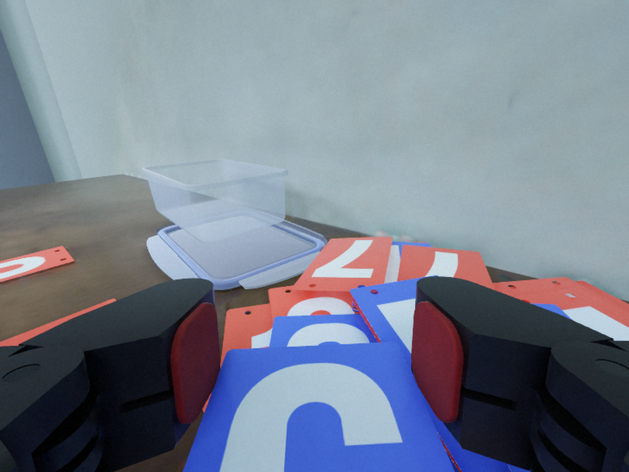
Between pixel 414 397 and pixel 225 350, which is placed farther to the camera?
pixel 225 350

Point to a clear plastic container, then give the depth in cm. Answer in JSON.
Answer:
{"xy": [240, 194], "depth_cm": 37.4}

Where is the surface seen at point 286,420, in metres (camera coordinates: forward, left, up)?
(0.099, 0.010, -0.063)

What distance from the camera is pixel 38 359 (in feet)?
0.219

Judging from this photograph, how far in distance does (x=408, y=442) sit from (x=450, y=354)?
32 millimetres

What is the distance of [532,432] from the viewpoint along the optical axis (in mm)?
75

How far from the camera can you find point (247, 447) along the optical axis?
91 millimetres

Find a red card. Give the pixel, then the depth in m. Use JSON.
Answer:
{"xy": [353, 264], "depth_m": 0.286}

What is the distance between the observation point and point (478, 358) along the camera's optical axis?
80 mm

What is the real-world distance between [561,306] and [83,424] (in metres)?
0.297

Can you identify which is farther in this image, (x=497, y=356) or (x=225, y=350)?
(x=225, y=350)

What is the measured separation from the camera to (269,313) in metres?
0.245

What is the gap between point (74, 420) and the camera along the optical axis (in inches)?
2.61

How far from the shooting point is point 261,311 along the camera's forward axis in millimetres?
248

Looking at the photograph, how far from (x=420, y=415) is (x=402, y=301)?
4.57 inches

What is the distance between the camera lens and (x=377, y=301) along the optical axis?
0.695 ft

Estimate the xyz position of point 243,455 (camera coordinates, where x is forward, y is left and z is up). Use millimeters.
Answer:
(89, 22, -67)

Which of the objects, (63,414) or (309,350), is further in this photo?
(309,350)

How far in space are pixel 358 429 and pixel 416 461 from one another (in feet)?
0.061
